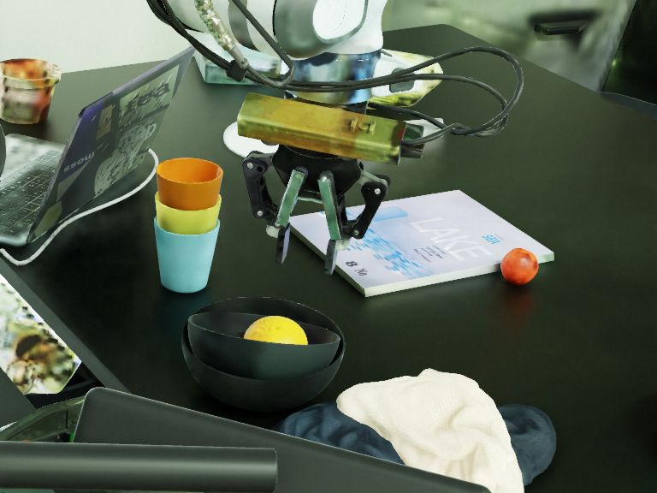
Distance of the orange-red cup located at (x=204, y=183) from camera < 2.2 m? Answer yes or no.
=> Yes.
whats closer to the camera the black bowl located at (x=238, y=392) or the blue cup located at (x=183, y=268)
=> I'd say the black bowl.
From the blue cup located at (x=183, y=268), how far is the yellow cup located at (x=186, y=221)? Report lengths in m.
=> About 0.06 m.
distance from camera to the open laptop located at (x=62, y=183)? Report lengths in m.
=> That's 1.50 m.
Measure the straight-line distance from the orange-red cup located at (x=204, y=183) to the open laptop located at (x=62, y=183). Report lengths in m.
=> About 0.21 m.
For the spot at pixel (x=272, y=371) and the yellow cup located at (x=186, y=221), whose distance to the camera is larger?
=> The yellow cup located at (x=186, y=221) sits farther back.
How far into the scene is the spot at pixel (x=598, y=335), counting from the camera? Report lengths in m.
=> It's roughly 1.47 m from the lens.
